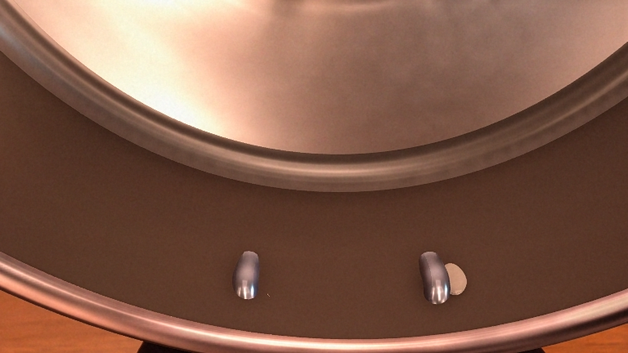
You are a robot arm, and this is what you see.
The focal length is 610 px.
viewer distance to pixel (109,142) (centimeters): 7.1
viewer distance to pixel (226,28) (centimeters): 6.8
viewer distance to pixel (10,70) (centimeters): 6.6
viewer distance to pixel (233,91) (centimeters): 7.3
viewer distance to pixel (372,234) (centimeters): 7.2
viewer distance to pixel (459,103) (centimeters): 7.4
